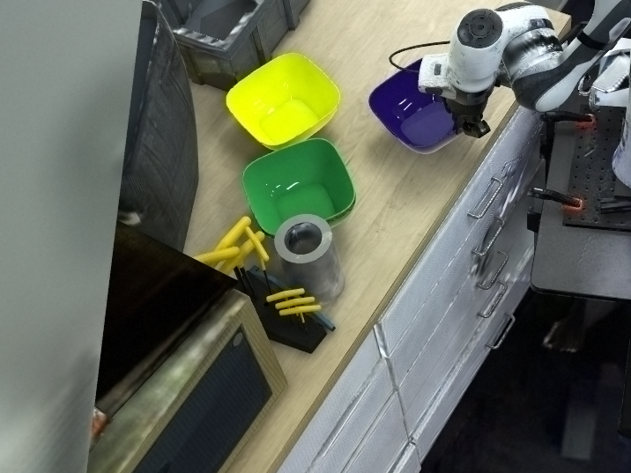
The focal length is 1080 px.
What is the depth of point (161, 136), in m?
1.988
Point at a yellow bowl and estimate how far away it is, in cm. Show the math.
Pixel: (268, 107)
Edge pixels: (247, 131), (322, 71)
Size in pixels = √((322 - 247)² + (131 - 71)²) = 96 px
Physical size ≈ 19.5 cm
Distance = focal length × physical size / size in pixels = 1080 × 19.5 / 96 = 219.4 cm
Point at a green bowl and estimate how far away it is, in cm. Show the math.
Pixel: (279, 189)
Edge pixels: (250, 206), (346, 167)
Size in pixels = √((346 - 250)² + (206 - 167)²) = 104 px
Physical size ≈ 19.8 cm
Distance = focal length × physical size / size in pixels = 1080 × 19.8 / 104 = 205.6 cm
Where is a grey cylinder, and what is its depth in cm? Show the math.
Pixel: (304, 258)
Edge pixels: (283, 269), (337, 251)
Size in pixels = √((337 - 283)² + (269 - 251)²) = 57 px
Physical size ≈ 10.2 cm
Distance = focal length × physical size / size in pixels = 1080 × 10.2 / 57 = 193.3 cm
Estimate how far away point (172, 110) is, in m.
2.041
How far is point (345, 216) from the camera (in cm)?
202.3
